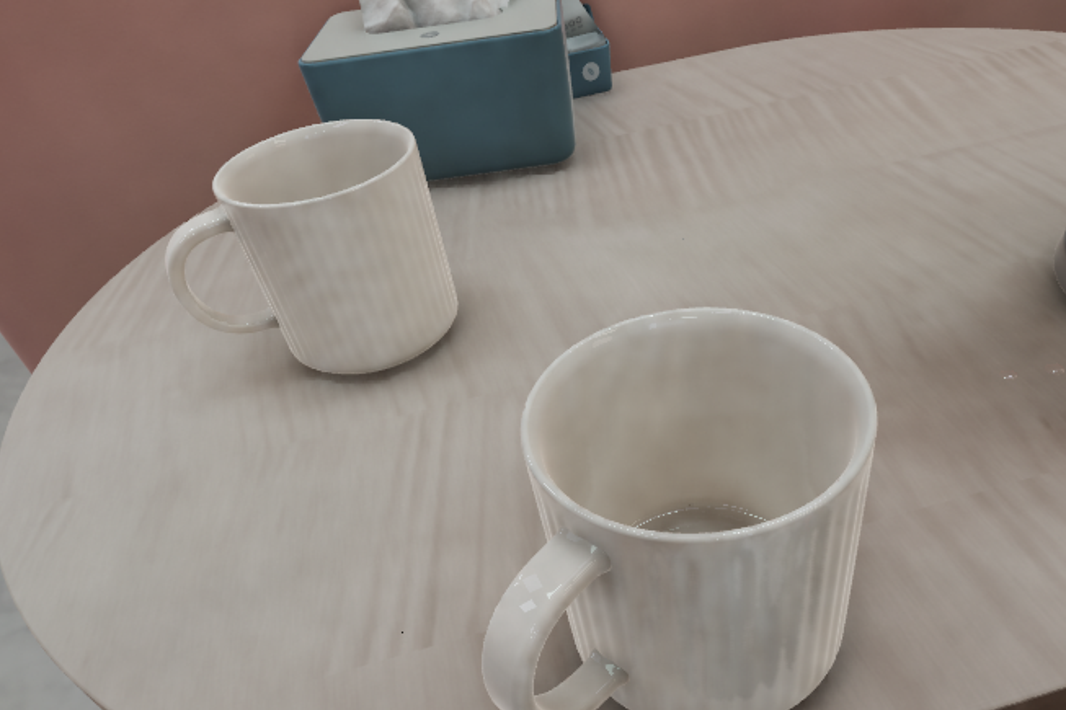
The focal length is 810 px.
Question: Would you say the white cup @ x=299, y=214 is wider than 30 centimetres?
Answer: no

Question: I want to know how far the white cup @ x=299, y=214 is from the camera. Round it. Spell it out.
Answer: thirty-three centimetres

